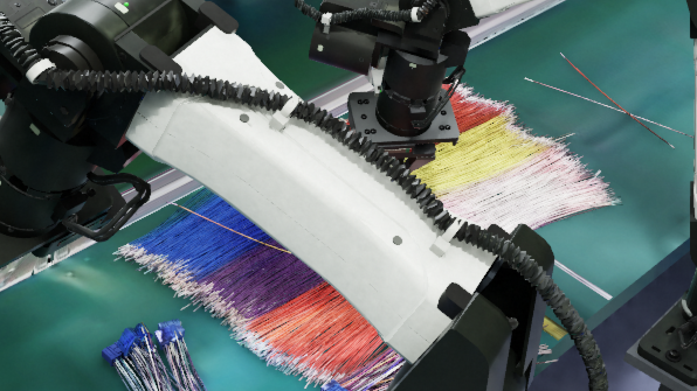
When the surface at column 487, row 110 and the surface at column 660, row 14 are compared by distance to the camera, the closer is the surface at column 487, row 110.
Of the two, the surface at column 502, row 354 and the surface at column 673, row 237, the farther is the surface at column 673, row 237.
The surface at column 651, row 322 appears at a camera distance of 241 centimetres.
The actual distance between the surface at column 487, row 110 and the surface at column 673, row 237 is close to 28 centimetres.
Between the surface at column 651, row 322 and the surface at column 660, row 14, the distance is 76 centimetres.
